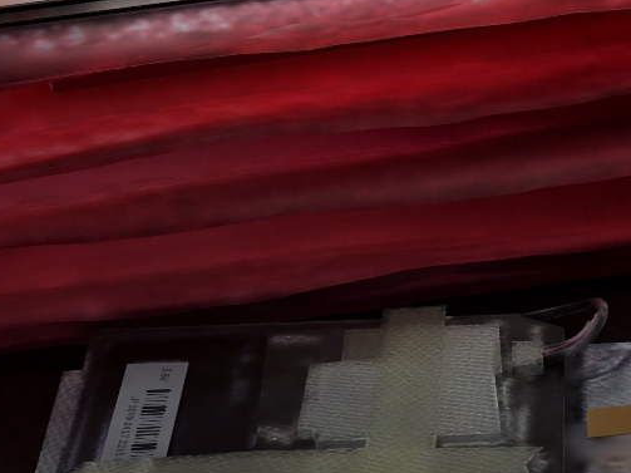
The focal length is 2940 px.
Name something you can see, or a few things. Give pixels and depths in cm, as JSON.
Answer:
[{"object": "electronic module", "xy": [294, 444], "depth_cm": 64.3}]

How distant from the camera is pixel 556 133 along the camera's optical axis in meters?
0.728

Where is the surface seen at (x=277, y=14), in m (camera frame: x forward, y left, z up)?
(0.730, 0.009, 0.055)

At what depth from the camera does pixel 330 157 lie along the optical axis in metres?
0.724

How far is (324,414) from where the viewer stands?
0.650 metres

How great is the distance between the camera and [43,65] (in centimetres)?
71.4

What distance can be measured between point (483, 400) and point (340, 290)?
0.083 metres

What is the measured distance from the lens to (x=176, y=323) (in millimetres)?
714

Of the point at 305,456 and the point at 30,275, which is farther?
the point at 30,275

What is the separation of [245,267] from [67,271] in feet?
0.144

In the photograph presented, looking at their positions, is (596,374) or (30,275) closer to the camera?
(596,374)

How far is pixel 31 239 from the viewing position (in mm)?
698

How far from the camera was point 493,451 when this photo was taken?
629mm

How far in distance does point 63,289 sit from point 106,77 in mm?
61

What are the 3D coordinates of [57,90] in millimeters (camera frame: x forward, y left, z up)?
(743, 65, 37)

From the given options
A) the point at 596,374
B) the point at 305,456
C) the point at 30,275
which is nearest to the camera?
the point at 305,456

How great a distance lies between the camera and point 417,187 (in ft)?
2.326
